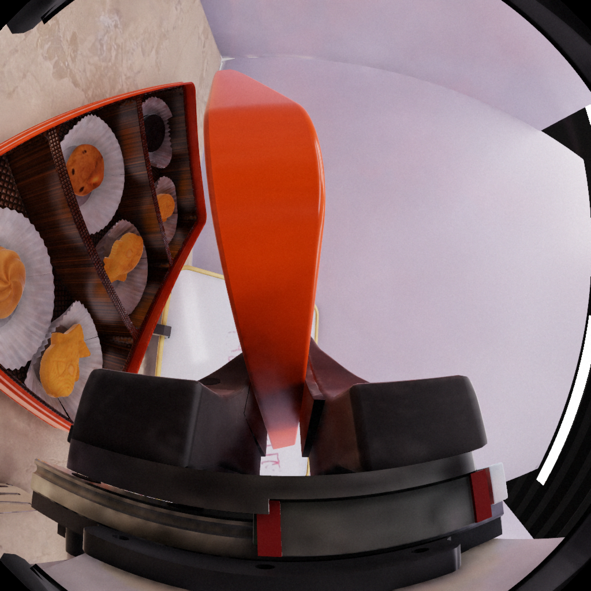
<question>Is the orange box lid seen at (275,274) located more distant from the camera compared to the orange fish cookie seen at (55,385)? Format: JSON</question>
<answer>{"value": false}</answer>
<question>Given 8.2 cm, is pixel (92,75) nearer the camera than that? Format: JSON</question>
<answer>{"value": false}</answer>
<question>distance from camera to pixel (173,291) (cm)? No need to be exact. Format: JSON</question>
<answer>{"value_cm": 35}</answer>
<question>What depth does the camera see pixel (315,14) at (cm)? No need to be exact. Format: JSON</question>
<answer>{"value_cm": 32}</answer>
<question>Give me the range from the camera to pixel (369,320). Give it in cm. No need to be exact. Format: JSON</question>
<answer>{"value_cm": 55}</answer>
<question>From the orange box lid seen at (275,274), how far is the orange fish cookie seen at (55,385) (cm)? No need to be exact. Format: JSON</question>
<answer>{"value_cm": 20}</answer>
